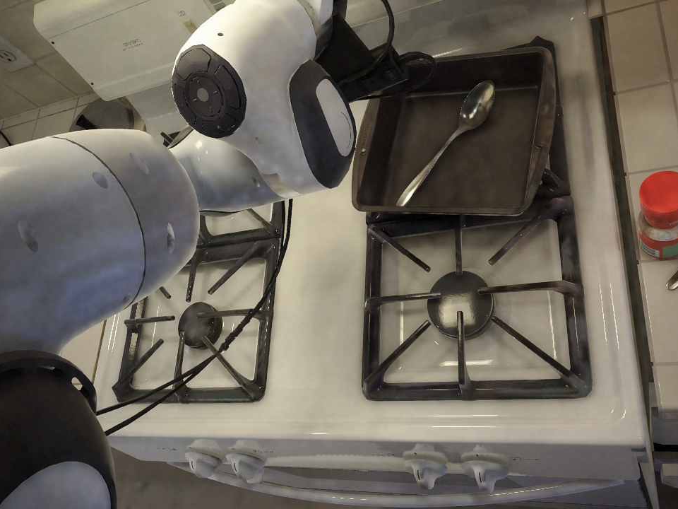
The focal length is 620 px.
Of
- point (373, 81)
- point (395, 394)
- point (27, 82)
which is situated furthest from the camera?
point (27, 82)

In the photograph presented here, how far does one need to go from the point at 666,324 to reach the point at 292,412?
0.438 meters

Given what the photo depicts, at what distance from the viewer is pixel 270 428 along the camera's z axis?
77.6 centimetres

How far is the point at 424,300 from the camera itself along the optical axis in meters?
0.791

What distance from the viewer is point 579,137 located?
0.754m

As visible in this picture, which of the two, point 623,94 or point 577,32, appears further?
point 577,32

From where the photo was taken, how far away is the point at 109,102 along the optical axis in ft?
3.754

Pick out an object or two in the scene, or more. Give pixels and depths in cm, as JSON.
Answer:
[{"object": "burner grate", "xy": [572, 293], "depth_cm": 68.0}, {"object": "utensil", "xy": [479, 111], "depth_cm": 78.3}, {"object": "red spice shaker", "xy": [661, 247], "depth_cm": 63.0}, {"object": "stove knob", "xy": [207, 466], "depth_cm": 88.4}]

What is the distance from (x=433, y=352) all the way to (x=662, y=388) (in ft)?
0.819

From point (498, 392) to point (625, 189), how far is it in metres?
0.295

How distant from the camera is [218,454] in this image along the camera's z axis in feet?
2.880

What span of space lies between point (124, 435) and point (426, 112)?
617 millimetres

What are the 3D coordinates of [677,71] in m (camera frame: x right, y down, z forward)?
(0.394, -0.212, 0.727)

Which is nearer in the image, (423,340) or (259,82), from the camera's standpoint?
(259,82)

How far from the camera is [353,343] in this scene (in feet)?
2.564

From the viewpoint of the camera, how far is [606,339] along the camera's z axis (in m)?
0.656

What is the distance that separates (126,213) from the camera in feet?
1.071

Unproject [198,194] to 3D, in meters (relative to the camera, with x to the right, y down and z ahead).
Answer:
(-0.130, -0.055, 0.565)
